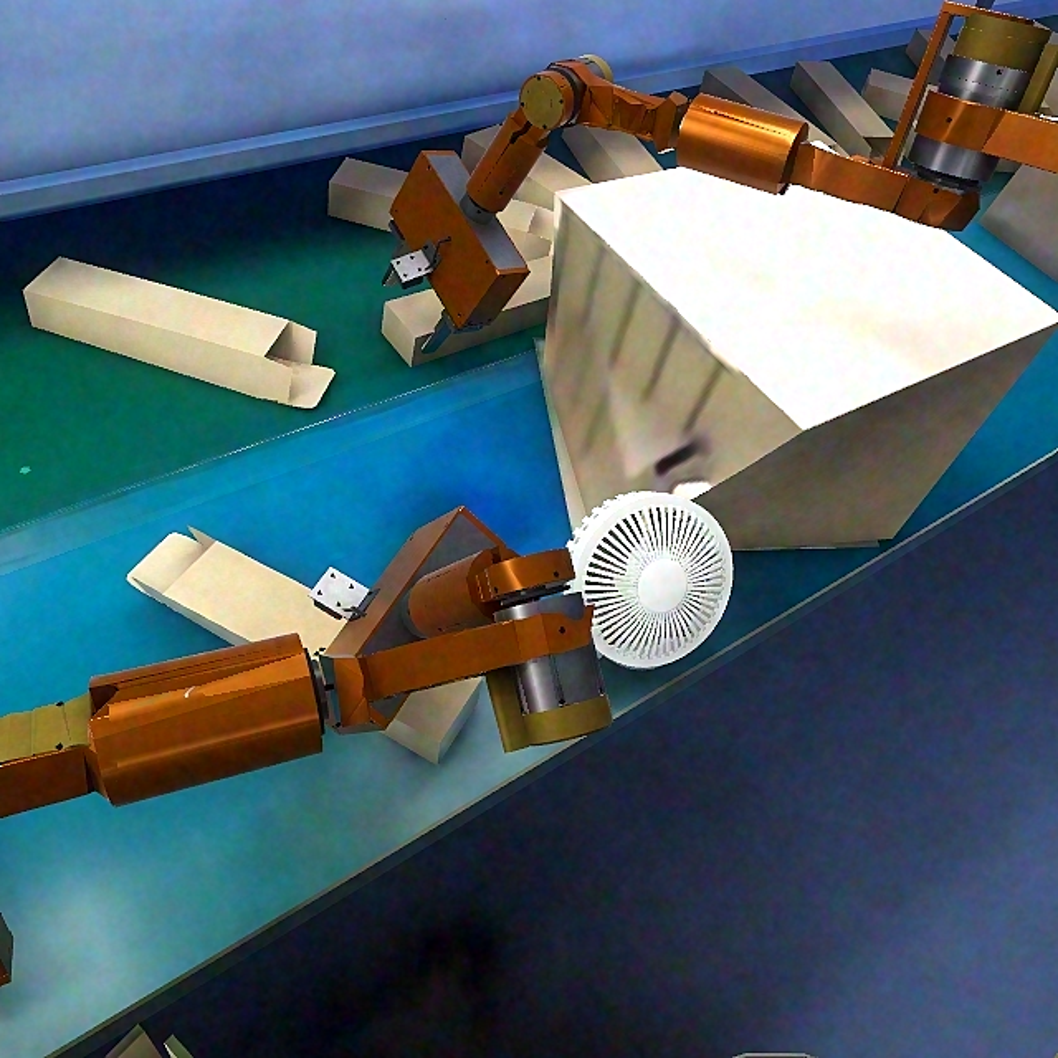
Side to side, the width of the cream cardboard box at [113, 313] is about nine centimetres.
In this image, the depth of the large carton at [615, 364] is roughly eighty-seven centimetres.
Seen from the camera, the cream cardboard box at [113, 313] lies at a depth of ninety-five centimetres.
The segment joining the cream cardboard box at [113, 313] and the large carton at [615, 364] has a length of fifty-two centimetres.
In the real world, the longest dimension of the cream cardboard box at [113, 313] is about thirty-two centimetres.
